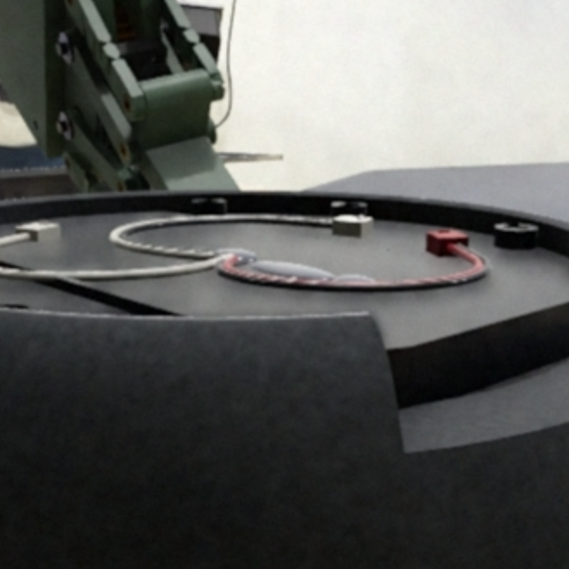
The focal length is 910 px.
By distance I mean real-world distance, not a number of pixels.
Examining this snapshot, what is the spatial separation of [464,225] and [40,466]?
0.436ft

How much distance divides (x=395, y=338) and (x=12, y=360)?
0.045 metres

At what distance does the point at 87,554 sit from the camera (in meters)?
0.093

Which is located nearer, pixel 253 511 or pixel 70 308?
pixel 253 511

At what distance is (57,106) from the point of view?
1.172ft

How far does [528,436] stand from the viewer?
0.103m

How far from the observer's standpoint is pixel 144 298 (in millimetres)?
133

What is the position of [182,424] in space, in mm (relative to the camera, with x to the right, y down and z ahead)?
(-11, 15, 94)

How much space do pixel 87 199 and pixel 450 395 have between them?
0.127 metres

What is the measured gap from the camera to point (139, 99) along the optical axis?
28.9 cm

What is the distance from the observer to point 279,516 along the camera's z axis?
93 millimetres

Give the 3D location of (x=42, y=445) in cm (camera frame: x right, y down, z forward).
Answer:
(-2.5, 1.7, 9.5)

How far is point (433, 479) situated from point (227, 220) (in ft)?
0.386

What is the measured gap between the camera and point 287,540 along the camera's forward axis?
9.3 centimetres

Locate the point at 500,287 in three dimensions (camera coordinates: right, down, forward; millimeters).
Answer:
(33, 1, 142)

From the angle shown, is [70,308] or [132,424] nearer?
[132,424]

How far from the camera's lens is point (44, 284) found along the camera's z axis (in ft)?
0.479

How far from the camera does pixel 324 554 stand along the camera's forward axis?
9.4 cm

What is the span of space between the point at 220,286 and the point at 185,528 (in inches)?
2.16

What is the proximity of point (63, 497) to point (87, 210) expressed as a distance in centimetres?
13.2
